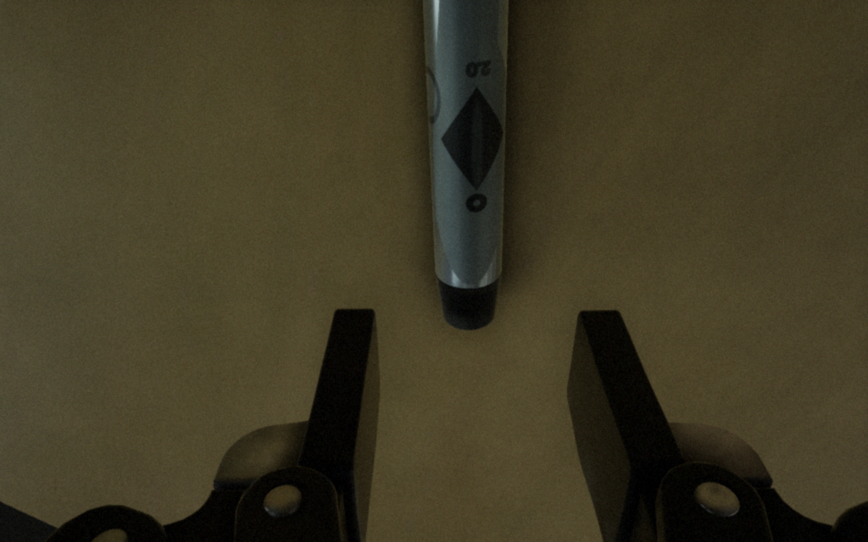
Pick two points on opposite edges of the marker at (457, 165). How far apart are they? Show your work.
Actual span ~ 1.5 cm
Edges: (430, 165), (504, 165)
Apparent span = 504 - 430 = 74 px
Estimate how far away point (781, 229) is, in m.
0.147
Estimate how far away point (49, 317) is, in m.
0.161
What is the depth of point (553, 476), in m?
0.195
